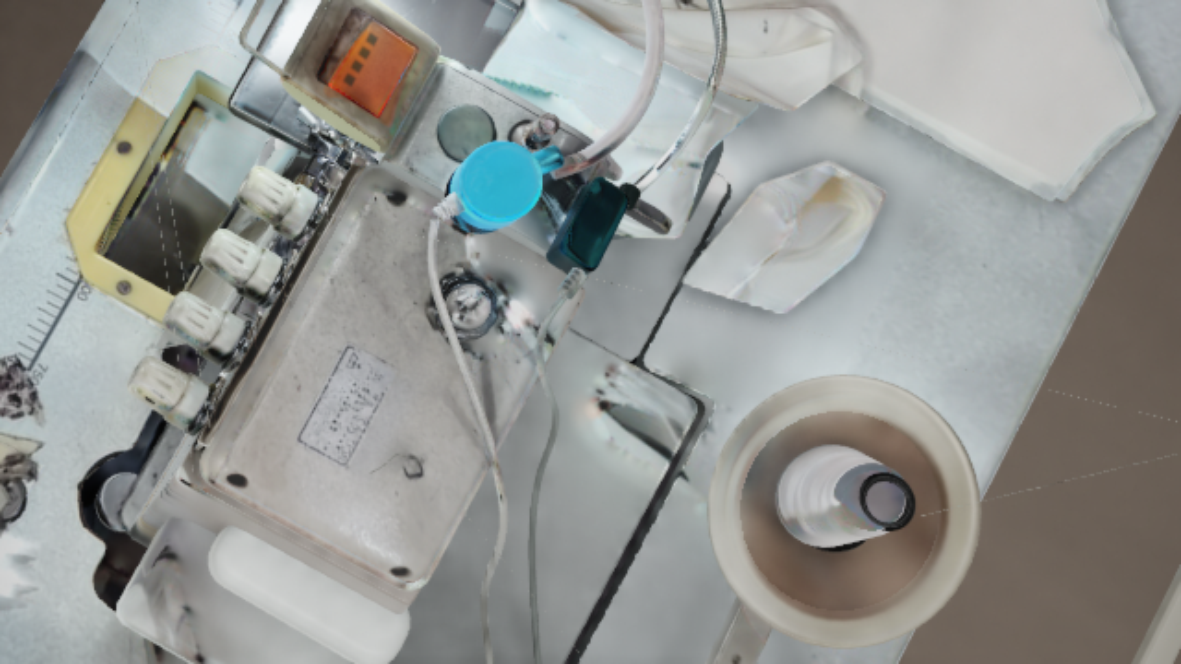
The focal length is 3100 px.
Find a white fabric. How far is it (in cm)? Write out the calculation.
Position in the image: (777, 233)
Edges: (740, 300), (848, 170)
Span in the image = sqrt((848 - 740)^2 + (300 - 170)^2) = 169 px
Physical span ≈ 9.3 cm
Distance = focal length * physical span / span in the image = 3100 * 9.3 / 169 = 170.6 cm
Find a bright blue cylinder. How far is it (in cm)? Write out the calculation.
Position in the image: (506, 166)
Edges: (465, 159), (532, 208)
Span in the image = sqrt((532 - 465)^2 + (208 - 159)^2) = 83 px
Physical span ≈ 3.6 cm
Distance = focal length * physical span / span in the image = 3100 * 3.6 / 83 = 134.5 cm
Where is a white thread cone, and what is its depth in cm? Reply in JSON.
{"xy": [820, 486], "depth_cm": 139.8}
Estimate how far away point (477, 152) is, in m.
1.357
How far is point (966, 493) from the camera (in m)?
1.485
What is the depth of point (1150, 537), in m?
2.476
